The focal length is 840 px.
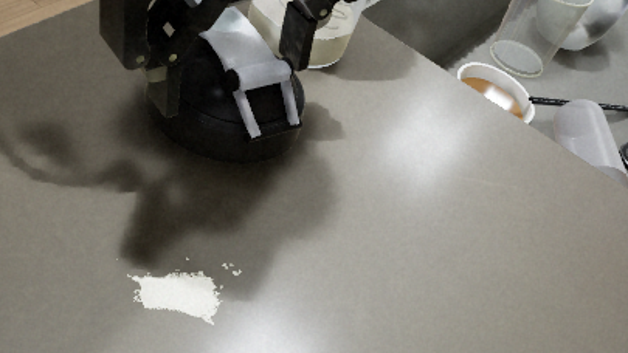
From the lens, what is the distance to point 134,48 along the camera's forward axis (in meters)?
0.388

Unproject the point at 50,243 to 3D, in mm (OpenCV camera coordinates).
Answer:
(-128, 33, 404)

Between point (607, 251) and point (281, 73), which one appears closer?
point (281, 73)

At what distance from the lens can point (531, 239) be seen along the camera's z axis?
0.511 m

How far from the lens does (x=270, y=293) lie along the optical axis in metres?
0.422

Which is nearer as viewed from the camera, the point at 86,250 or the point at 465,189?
the point at 86,250

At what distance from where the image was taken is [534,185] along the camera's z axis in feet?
1.805

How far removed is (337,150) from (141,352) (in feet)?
0.633

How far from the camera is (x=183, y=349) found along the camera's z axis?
1.260 ft

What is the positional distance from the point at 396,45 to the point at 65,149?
0.272m

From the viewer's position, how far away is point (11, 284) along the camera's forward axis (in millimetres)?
382

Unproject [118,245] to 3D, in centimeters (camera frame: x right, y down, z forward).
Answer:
(-9.7, 3.4, 41.6)

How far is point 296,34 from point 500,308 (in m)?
0.188

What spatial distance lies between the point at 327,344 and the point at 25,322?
0.466ft

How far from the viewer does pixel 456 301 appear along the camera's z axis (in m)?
0.456

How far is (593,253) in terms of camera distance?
1.701 ft

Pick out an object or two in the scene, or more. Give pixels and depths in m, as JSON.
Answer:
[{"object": "tall glass", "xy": [548, 14], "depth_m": 0.952}]

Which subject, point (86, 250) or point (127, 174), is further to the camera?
point (127, 174)
